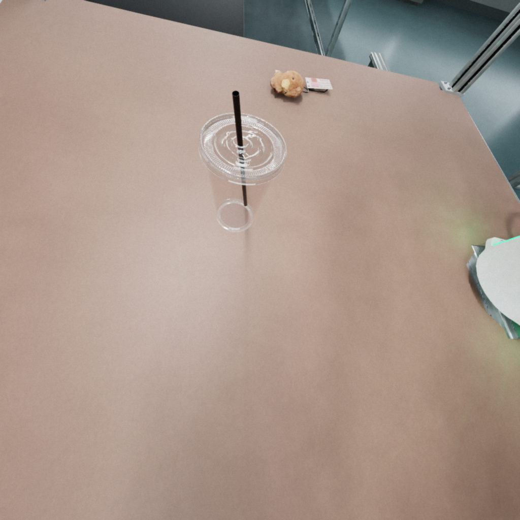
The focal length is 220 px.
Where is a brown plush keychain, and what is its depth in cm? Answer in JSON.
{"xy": [285, 83], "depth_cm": 48.8}
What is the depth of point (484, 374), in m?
0.339
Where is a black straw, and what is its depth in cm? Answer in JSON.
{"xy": [237, 98], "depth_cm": 18.1}
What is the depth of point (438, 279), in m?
0.394
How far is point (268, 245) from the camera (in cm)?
35.8
